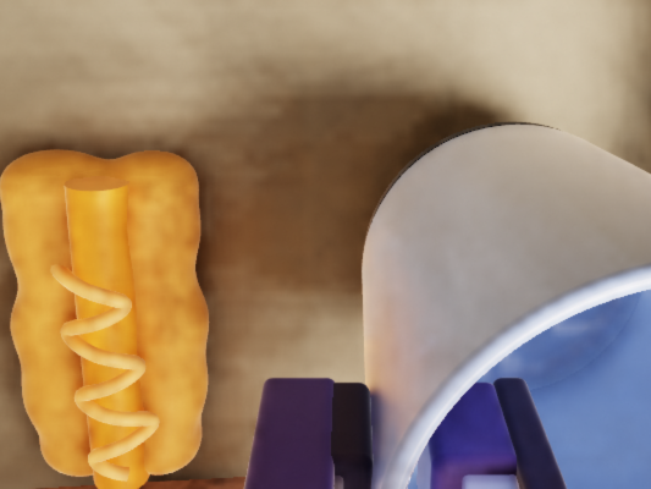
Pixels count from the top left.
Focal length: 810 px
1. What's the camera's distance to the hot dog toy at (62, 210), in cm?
~20.8 cm.
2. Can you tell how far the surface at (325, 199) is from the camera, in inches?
~9.1 in.
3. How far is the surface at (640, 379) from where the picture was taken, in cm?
~18.1 cm.
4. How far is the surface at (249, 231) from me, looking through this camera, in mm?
~234 mm.
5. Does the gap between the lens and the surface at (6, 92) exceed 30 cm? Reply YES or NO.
NO.
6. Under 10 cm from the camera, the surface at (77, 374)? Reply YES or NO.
NO.
